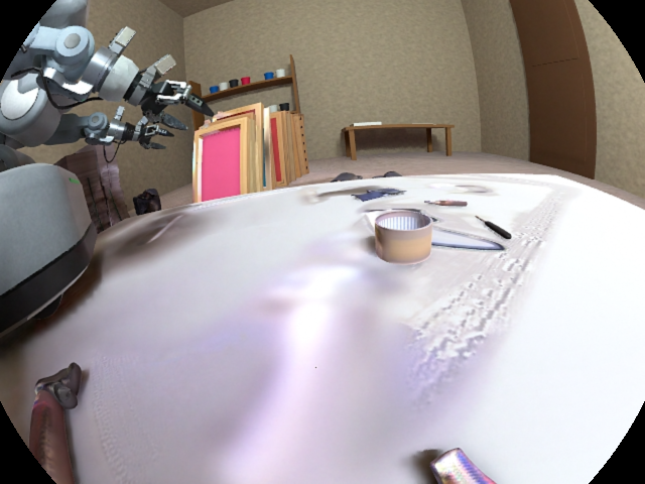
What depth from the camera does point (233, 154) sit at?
106.5cm

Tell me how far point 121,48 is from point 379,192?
2.224ft

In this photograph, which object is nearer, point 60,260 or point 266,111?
point 60,260

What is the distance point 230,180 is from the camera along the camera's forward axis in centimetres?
107.4

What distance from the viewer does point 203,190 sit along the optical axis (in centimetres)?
110.7

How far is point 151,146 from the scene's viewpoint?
0.722 meters

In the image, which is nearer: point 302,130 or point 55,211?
point 55,211

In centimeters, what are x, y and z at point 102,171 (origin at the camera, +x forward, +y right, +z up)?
(89.5, -115.0, 36.6)

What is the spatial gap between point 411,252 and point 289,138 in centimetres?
139.7

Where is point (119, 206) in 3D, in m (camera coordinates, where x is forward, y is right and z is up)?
(1.042, -1.127, 0.199)

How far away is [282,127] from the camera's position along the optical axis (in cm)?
133.5

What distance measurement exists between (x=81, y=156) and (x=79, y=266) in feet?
3.266

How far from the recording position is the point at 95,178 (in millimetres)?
846

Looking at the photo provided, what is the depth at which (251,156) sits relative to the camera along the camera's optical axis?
1059mm

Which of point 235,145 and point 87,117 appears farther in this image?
point 235,145

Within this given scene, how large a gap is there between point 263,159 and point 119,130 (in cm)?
79.6

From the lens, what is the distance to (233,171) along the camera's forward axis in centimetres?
106.9
